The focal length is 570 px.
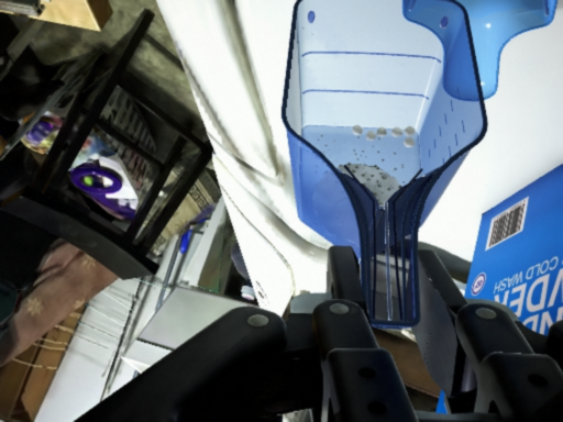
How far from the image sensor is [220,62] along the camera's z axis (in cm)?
42.1

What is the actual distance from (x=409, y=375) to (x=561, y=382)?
63.7cm

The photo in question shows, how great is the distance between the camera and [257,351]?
112 millimetres

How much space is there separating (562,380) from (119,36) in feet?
6.69

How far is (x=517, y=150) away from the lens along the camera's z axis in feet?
1.19

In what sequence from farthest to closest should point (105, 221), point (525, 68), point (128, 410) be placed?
1. point (105, 221)
2. point (525, 68)
3. point (128, 410)

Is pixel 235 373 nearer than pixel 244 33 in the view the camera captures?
Yes

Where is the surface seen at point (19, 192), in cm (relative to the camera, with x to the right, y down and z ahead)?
(-73.4, -5.1, 158.8)

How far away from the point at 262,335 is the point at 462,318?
4.5 centimetres

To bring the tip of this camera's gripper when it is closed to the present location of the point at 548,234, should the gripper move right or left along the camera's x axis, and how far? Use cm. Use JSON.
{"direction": "right", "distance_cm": 12.8}

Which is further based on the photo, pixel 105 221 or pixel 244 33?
pixel 105 221

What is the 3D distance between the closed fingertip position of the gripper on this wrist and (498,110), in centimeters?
21.0

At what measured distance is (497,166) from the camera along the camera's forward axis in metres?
0.38

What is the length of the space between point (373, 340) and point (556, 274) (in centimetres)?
23.7

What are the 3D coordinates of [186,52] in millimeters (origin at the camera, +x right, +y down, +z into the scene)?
(-81, -136, 486)

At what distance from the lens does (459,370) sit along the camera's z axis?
0.13 m

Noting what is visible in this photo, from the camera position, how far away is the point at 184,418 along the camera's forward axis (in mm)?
97

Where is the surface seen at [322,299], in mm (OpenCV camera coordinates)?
(10, 22, 141)

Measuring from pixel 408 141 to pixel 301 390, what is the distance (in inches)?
6.06

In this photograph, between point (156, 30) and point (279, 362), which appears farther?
point (156, 30)

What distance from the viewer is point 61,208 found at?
1599 millimetres

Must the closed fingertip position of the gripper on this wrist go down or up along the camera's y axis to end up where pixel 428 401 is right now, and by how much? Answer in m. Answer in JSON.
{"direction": "down", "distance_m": 0.246}

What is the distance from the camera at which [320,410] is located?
5.02 inches

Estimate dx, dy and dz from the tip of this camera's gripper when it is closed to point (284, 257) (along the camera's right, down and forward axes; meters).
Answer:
(-0.026, 0.038, 0.521)

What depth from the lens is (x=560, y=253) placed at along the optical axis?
31.6 cm

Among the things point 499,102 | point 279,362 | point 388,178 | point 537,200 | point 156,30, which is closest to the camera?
point 279,362
